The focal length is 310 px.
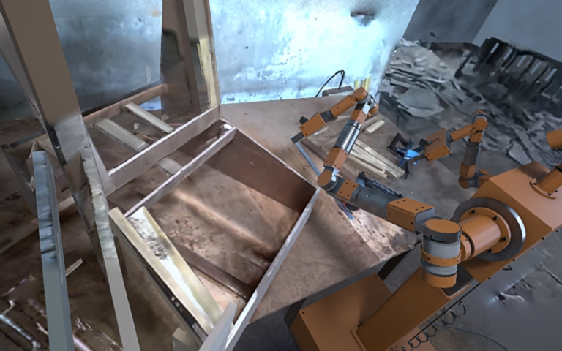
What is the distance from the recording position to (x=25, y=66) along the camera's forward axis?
48.2 centimetres

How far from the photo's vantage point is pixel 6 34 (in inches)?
21.94

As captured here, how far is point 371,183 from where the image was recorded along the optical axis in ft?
4.968

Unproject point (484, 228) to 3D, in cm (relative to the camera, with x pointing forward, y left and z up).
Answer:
(72.9, -48.3, -12.6)

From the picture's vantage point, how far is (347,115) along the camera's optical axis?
6.676ft

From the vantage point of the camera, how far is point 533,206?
742mm

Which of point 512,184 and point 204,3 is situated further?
point 204,3

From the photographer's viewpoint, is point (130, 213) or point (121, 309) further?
point (130, 213)

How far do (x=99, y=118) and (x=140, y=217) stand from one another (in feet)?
1.476

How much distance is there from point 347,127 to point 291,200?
447mm

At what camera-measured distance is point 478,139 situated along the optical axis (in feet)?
4.186

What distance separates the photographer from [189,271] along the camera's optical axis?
808mm

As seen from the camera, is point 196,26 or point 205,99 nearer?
point 196,26

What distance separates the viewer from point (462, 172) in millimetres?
1386

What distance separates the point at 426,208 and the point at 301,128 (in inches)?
19.80

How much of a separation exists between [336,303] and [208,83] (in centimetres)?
126.6

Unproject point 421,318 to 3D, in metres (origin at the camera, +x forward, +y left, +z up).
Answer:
(1.153, -0.528, -0.536)
